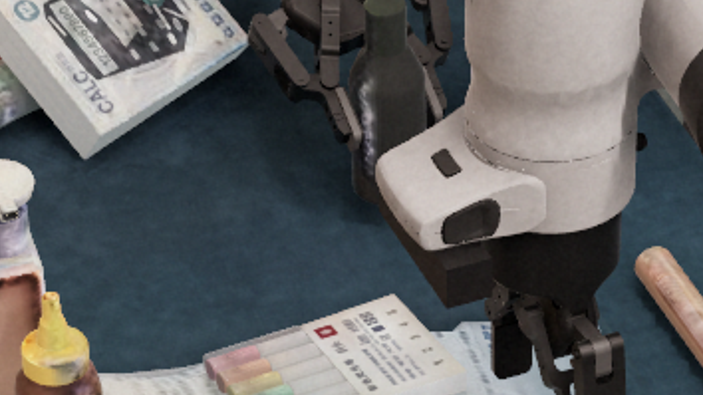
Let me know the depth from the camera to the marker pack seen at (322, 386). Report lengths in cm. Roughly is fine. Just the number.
232
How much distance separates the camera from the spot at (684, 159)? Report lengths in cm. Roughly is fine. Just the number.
258
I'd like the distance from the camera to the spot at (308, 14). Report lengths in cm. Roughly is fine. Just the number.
251
